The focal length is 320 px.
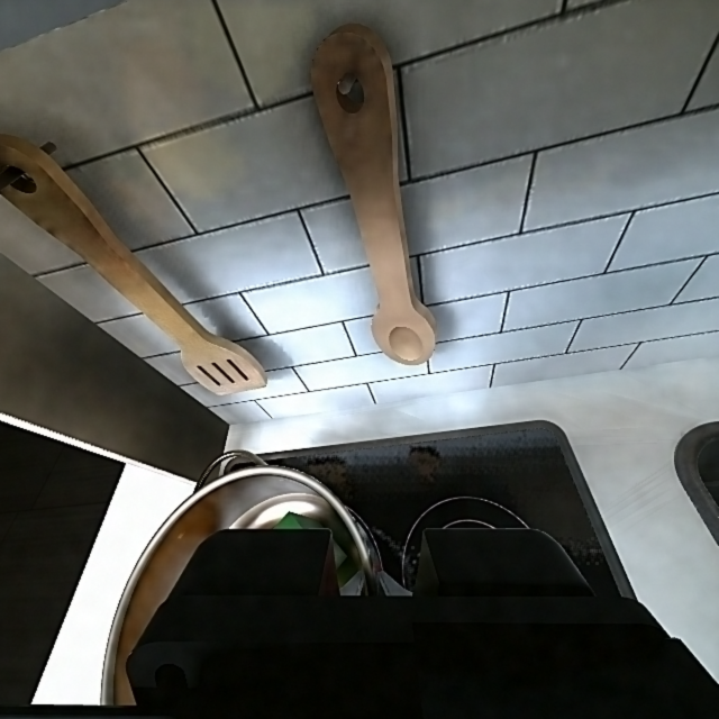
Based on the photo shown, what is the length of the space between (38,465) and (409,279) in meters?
1.503

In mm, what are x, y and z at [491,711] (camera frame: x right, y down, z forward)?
(12, 32, 29)

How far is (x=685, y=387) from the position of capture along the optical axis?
0.237 meters

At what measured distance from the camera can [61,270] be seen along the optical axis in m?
0.164

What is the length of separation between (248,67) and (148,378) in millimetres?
199

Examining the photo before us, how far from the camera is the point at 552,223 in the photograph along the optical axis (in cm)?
15.1

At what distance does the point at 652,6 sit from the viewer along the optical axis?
0.311 feet

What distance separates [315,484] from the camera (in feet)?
0.498

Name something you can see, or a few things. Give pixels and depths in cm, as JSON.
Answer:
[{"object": "wooden slotted spatula", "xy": [219, 363], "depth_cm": 19.3}, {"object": "wooden spoon", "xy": [402, 334], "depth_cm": 18.3}]

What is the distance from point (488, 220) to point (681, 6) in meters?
0.076

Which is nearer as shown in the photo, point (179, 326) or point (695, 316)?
point (179, 326)

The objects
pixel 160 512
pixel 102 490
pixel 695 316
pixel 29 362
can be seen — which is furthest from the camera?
pixel 102 490

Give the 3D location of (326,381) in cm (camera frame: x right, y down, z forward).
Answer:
(-2.6, 1.7, 25.6)

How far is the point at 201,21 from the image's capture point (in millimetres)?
95

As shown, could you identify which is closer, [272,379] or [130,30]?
[130,30]

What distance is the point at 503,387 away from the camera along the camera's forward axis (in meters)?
0.270

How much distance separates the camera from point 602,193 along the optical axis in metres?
0.140

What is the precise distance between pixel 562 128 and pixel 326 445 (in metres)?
0.247
